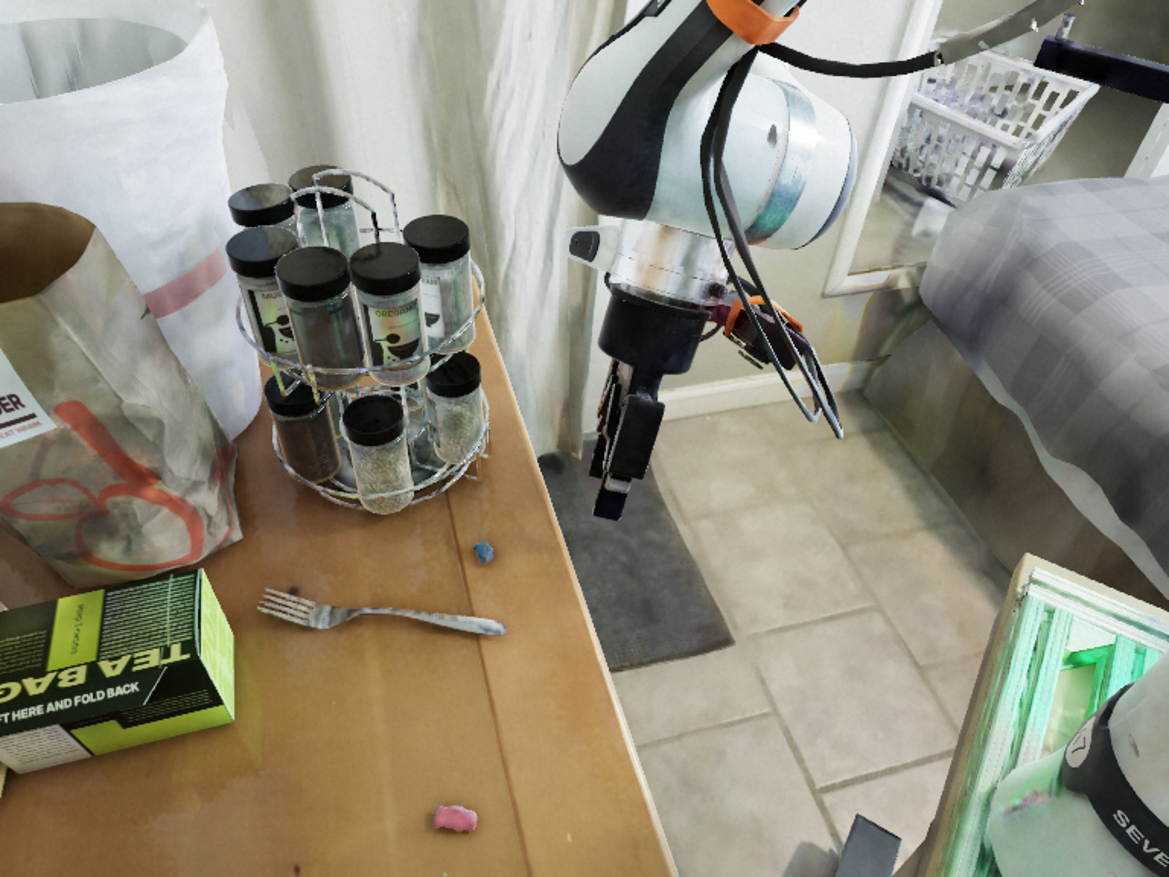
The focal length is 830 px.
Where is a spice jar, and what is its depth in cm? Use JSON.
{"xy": [375, 440], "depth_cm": 60.4}
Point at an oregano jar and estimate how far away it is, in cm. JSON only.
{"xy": [398, 338], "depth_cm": 55.0}
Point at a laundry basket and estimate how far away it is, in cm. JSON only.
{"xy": [961, 146], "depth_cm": 206.9}
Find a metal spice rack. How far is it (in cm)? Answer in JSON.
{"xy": [346, 478], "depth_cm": 69.9}
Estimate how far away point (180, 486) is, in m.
0.573
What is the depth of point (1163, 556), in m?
1.300
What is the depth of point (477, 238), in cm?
141.8
